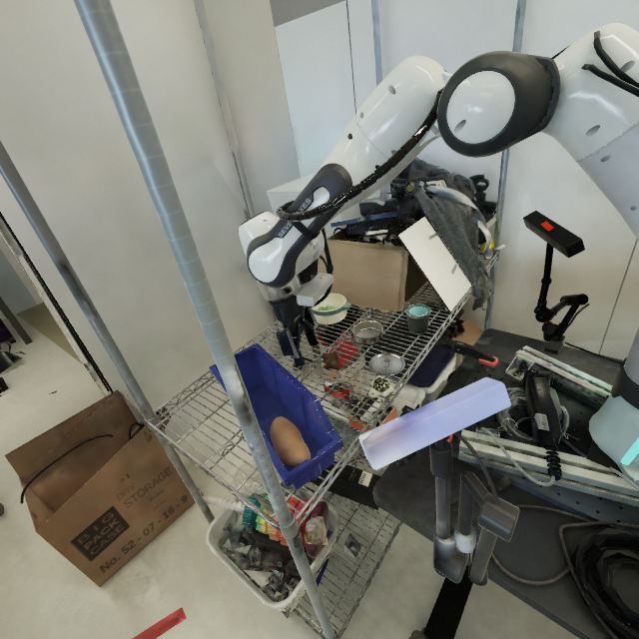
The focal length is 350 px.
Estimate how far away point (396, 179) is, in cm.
133.7
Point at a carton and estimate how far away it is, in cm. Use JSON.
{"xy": [123, 502], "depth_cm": 125.2}
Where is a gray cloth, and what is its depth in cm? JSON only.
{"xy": [436, 213], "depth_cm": 124.9}
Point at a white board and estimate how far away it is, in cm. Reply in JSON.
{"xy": [419, 239], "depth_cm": 117.5}
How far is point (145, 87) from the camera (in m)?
1.315
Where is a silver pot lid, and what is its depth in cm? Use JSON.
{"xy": [377, 363], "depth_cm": 97.7}
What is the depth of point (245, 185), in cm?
174.1
